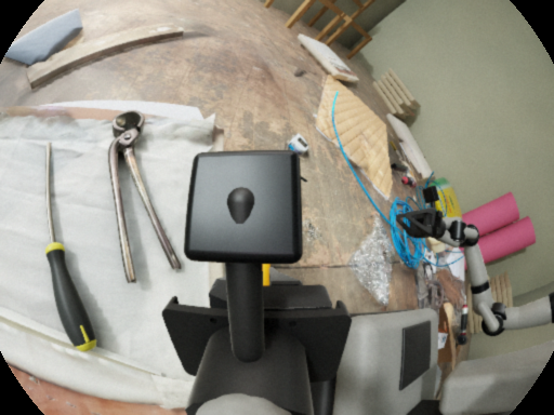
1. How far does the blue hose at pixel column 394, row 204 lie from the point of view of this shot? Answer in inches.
37.4 inches from the camera.
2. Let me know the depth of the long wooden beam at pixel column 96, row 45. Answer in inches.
Estimated at 14.0 inches.
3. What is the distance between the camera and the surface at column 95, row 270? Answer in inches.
Approximately 6.8 inches.
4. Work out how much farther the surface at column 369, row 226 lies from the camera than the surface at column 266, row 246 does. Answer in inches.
Approximately 27.2 inches.
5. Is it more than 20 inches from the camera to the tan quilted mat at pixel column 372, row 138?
Yes
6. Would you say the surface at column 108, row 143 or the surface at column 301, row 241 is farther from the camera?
That would be the surface at column 108, row 143.
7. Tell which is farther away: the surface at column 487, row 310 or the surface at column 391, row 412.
The surface at column 487, row 310 is farther.
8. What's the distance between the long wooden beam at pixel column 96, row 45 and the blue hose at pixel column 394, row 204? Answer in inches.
About 53.8 inches, straight-line.
